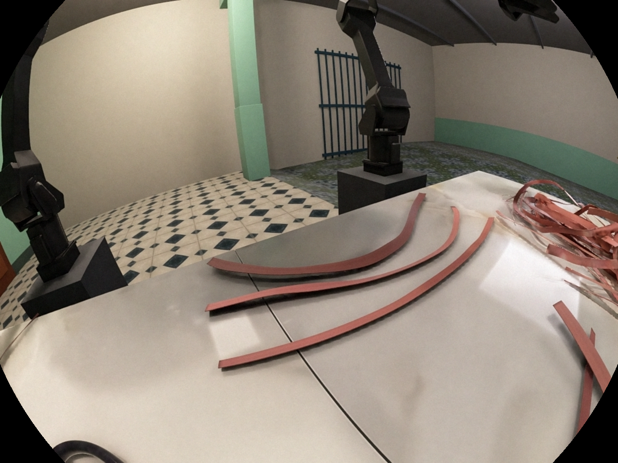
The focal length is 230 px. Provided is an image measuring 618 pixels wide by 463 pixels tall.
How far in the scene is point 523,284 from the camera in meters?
0.131

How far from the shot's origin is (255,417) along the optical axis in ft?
0.269

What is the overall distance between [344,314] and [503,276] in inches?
5.64

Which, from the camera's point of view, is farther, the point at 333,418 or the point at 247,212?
the point at 247,212

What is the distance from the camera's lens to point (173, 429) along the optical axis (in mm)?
70

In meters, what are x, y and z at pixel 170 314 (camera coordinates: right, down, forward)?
(-0.103, 0.062, 0.143)

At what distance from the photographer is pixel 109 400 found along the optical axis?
2.89 inches

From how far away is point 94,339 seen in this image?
111 mm

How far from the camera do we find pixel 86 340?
10.8 centimetres

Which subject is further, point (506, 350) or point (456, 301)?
point (456, 301)

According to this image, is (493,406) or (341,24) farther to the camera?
(341,24)

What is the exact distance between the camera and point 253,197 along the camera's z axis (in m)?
1.919

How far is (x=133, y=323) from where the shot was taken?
0.132 meters

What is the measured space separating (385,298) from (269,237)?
114.8 centimetres

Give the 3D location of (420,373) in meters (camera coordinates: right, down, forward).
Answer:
(0.058, 0.074, 0.095)

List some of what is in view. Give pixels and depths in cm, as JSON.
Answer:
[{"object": "reddish-pink strip", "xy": [262, 355], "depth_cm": 11.2}, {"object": "long pinkish-red strip", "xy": [560, 308], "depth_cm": 8.5}]

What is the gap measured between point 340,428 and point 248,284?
12.3 cm

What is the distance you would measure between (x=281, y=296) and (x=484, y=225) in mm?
244
